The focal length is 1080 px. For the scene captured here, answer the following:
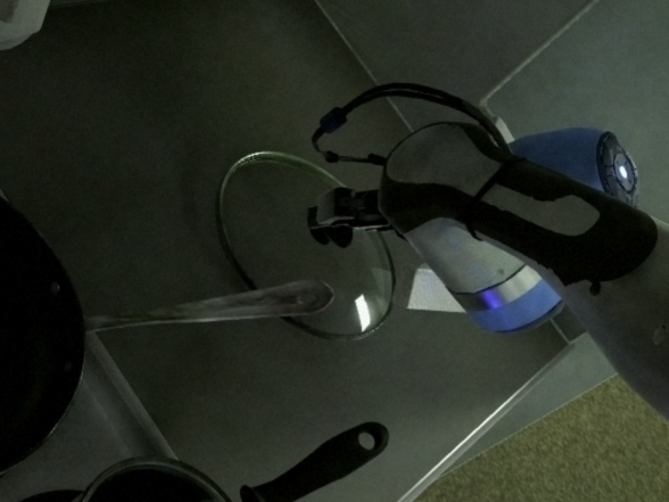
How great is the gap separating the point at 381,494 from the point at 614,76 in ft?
1.843

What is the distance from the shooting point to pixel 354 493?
1.017m

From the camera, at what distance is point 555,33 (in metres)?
1.264

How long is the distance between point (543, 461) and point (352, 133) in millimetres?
1637

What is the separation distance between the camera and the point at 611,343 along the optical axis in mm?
653

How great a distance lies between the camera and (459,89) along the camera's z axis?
53.45 inches

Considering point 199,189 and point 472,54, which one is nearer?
point 199,189

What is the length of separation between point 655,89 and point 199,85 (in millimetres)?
518

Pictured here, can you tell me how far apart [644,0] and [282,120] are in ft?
1.415

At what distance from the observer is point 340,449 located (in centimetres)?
88.4

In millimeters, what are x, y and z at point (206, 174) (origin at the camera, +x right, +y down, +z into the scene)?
(-134, -80, 1126)

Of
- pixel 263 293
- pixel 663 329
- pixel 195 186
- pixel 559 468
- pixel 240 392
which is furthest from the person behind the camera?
pixel 559 468

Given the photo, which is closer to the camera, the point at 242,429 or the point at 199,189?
the point at 242,429

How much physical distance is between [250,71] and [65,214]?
0.370 meters

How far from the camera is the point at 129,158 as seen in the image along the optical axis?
106.8 centimetres

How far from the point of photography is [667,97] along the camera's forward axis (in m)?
1.223

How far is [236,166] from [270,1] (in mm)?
349

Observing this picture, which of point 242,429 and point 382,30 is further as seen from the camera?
point 382,30

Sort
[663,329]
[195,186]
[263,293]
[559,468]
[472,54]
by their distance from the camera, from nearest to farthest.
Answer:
[663,329] < [263,293] < [195,186] < [472,54] < [559,468]

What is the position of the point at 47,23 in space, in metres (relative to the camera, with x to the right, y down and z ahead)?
(-0.294, -0.233, 1.099)

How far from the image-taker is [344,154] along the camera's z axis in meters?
1.295

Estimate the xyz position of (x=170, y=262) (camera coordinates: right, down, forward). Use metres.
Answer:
(-0.157, 0.011, 1.029)

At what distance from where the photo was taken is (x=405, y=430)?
110.5cm
